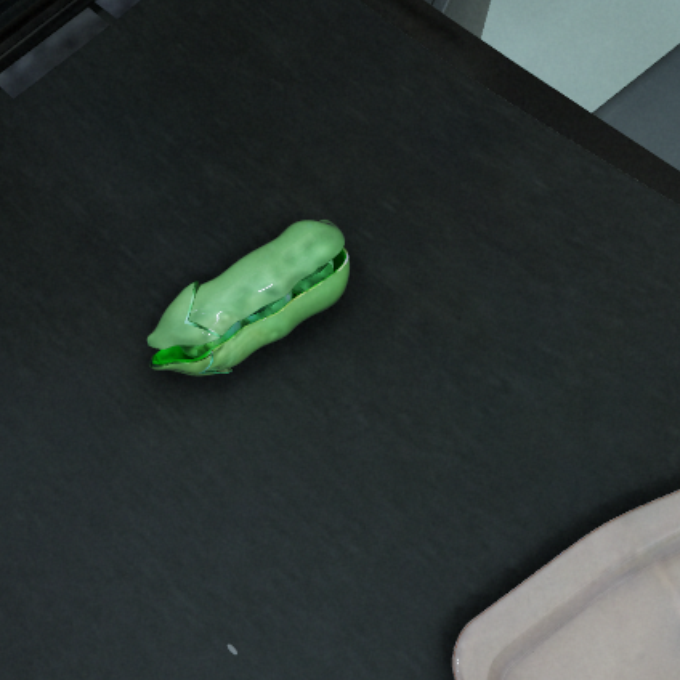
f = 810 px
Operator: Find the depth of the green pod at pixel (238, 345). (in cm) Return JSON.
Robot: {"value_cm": 30}
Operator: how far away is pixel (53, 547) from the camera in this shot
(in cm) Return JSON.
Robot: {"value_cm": 29}
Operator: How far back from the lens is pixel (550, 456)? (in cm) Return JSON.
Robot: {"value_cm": 31}
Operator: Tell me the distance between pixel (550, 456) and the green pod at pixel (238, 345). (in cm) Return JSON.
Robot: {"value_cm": 12}
